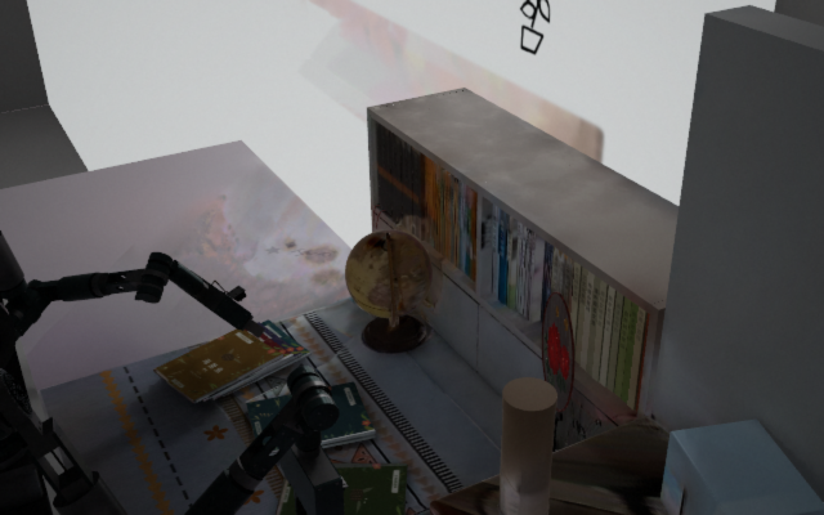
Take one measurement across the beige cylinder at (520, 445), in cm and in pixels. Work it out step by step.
Real span ≈ 6.9 cm
Opposite edges: (501, 445), (552, 447)
Apparent span = sqrt((552 - 501)^2 + (447 - 445)^2) = 51 px
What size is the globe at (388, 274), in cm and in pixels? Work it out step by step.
Real span ≈ 28.2 cm
Opposite edges: (388, 229), (388, 352)
Apparent span = 352 - 229 = 123 px
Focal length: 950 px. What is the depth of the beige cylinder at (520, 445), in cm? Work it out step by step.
Distance from the camera = focal length * real span / apparent span = 950 * 6.9 / 51 = 128.5 cm
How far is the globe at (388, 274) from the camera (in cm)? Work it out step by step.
Distance from the camera = focal length * real span / apparent span = 950 * 28.2 / 123 = 217.8 cm
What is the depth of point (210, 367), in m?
2.051
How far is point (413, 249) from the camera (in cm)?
205.1
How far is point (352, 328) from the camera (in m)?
2.227
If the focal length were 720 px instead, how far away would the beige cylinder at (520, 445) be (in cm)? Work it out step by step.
Distance from the camera = focal length * real span / apparent span = 720 * 6.9 / 51 = 97.4 cm
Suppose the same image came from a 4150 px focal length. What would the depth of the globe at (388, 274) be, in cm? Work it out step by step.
Distance from the camera = focal length * real span / apparent span = 4150 * 28.2 / 123 = 951.5 cm
